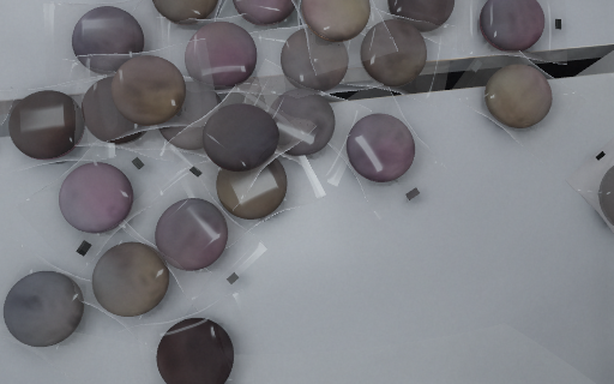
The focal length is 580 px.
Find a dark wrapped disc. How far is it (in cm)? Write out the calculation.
Position in the image: (245, 149)
Endpoints: (211, 111), (266, 166)
Size in pixels = sqrt((266 - 211)**2 + (166 - 111)**2) = 78 px
Physical size ~ 4.8 cm
Depth = focal length * physical size / size in pixels = 580 * 4.8 / 78 = 35.7 cm
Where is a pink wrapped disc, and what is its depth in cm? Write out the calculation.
Position in the image: (122, 186)
Endpoints: (43, 237), (146, 156)
Size in pixels = sqrt((146 - 43)**2 + (237 - 156)**2) = 131 px
Physical size ~ 8.0 cm
Depth = focal length * physical size / size in pixels = 580 * 8.0 / 131 = 35.4 cm
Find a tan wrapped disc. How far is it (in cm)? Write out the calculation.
Position in the image: (136, 275)
Endpoints: (94, 250), (172, 320)
Size in pixels = sqrt((172 - 94)**2 + (320 - 250)**2) = 105 px
Physical size ~ 6.4 cm
Depth = focal length * physical size / size in pixels = 580 * 6.4 / 105 = 35.4 cm
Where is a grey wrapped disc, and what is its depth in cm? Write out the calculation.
Position in the image: (68, 329)
Endpoints: (22, 346), (65, 272)
Size in pixels = sqrt((65 - 22)**2 + (346 - 272)**2) = 86 px
Physical size ~ 4.8 cm
Depth = focal length * physical size / size in pixels = 580 * 4.8 / 86 = 32.4 cm
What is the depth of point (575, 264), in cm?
39.7
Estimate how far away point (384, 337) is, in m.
0.38
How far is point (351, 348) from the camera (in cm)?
37.4
